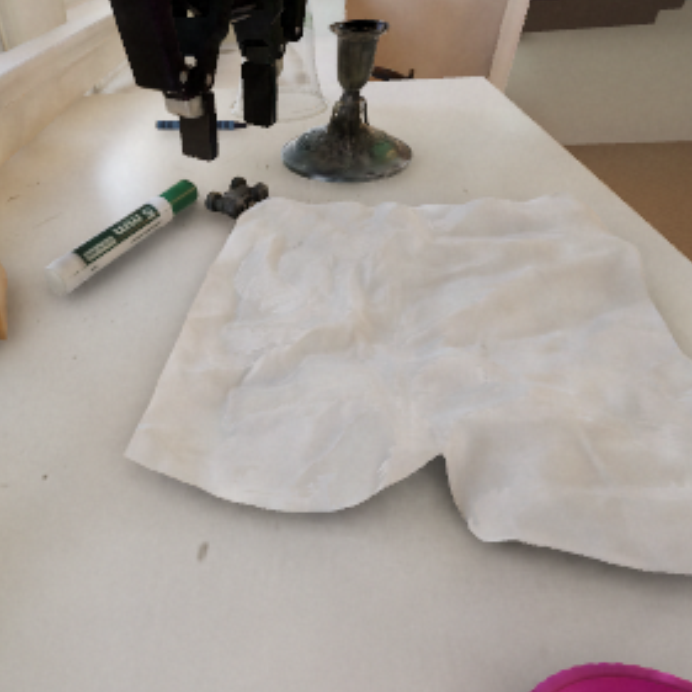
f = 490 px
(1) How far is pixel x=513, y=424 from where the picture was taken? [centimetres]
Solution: 18.4 centimeters.
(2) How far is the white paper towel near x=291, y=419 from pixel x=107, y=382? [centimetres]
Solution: 8.0 centimeters.
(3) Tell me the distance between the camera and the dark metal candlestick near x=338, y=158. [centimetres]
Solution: 33.9 centimeters.
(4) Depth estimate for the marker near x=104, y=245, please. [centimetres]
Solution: 23.4 centimeters.
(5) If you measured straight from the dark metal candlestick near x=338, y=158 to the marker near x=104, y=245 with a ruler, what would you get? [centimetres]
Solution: 17.8 centimeters.
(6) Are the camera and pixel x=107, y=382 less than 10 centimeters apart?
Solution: No.
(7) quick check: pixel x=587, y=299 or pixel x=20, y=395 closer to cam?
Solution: Pixel x=20, y=395.
